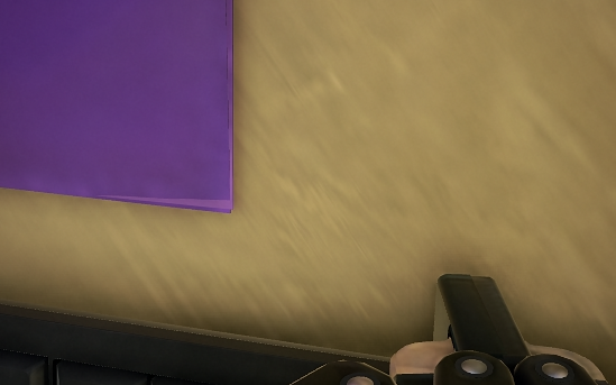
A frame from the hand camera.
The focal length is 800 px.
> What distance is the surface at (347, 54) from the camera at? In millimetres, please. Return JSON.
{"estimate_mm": 166}
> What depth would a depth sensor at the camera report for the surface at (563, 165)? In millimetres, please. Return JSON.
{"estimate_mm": 161}
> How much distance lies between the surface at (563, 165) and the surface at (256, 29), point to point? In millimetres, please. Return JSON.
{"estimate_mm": 70}
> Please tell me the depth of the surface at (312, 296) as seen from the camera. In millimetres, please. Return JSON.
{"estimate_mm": 184}
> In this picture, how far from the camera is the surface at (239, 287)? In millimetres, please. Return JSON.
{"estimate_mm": 189}
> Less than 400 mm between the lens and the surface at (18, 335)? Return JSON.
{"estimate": true}
